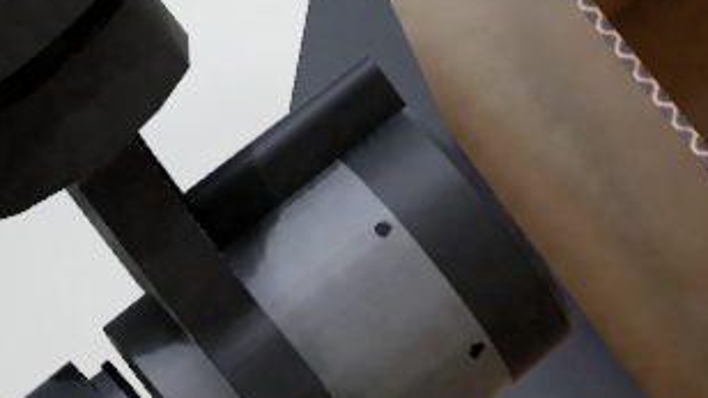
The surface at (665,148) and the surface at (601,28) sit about 0.030 m from each other.
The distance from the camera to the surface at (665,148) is 0.867 m.
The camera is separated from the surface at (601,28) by 0.858 m.
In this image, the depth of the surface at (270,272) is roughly 0.782 m.
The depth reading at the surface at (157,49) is 0.762 m.
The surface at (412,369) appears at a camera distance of 0.781 m.
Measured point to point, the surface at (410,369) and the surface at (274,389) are 0.028 m apart.
